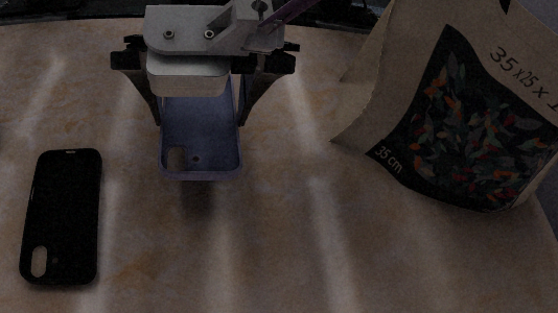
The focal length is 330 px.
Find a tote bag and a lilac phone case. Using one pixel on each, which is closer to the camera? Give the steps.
Tote bag: at (522, 106), depth ≈ 23.1 cm
Lilac phone case: at (222, 155), depth ≈ 31.0 cm
Depths: 23.1 < 31.0
Closer to the camera: tote bag
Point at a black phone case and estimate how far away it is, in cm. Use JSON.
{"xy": [56, 216], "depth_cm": 29.0}
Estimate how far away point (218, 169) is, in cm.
29.9
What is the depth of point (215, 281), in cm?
27.5
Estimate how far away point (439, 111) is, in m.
0.306
